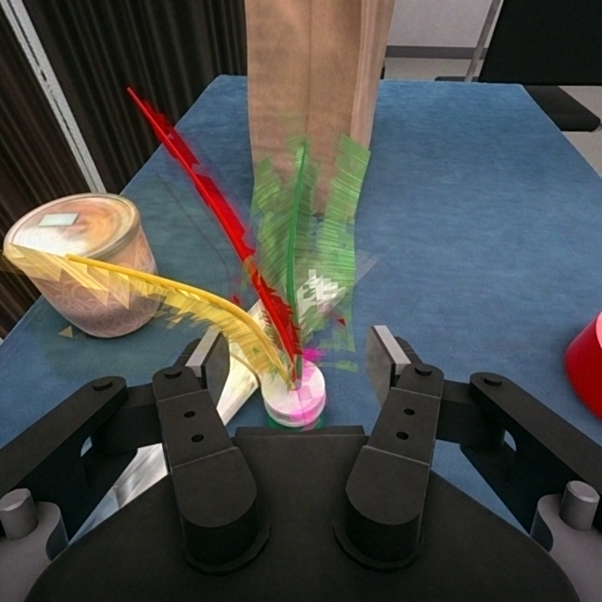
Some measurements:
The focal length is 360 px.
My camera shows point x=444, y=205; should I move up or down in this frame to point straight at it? up
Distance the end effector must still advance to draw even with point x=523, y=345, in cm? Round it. 12
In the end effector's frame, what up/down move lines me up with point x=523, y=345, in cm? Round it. down: 5
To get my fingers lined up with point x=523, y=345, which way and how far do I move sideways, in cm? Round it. right: 18
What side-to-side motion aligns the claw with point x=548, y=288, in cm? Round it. right: 23
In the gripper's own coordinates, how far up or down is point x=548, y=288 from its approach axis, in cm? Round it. down: 2
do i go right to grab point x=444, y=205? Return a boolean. True
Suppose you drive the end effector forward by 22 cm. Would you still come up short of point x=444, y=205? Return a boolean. True
